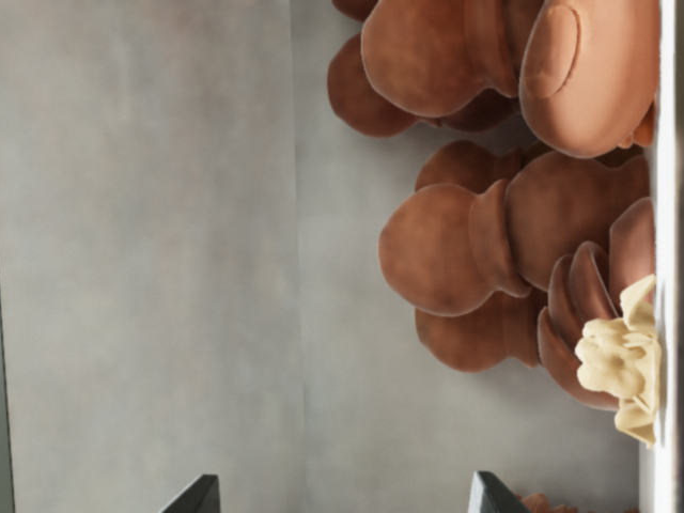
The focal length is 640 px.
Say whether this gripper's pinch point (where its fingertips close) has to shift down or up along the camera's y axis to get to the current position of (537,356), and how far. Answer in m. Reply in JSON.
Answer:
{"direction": "down", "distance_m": 0.029}

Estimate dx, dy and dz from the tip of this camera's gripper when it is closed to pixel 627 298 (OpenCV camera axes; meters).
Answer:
(0.109, -0.026, 0.132)

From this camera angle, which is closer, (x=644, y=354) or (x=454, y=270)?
(x=644, y=354)

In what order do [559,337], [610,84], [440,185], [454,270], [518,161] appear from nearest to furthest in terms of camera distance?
[610,84] → [559,337] → [454,270] → [440,185] → [518,161]

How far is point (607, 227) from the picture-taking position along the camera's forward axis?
345 millimetres

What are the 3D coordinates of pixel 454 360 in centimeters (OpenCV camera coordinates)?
(8.3, 7.7, 47.1)

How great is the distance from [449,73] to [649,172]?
0.414 feet

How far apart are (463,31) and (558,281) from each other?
159mm

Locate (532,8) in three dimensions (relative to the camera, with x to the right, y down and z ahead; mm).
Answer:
(103, -134, 344)

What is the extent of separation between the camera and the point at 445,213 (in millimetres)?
383

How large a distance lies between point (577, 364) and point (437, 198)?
13.7 cm

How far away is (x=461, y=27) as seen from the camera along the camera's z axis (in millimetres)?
371

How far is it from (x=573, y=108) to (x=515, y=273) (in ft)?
0.401

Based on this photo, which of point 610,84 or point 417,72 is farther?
point 417,72

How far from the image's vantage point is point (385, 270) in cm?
41.1

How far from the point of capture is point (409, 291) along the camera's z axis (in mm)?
397

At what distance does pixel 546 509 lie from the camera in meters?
0.526

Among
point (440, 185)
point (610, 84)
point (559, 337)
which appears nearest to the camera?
point (610, 84)

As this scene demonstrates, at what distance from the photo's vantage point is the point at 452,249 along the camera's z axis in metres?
0.377

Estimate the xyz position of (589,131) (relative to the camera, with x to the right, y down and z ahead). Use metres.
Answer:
(0.105, -0.053, 0.271)

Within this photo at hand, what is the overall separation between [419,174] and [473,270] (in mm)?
136

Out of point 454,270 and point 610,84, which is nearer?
point 610,84

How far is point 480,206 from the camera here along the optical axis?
1.255 ft

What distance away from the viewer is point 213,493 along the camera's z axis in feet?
0.345

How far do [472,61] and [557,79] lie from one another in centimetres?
11.1

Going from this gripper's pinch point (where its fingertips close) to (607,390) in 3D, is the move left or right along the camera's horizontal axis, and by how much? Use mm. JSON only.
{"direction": "right", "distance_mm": 98}

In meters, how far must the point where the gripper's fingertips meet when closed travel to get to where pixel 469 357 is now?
0.366
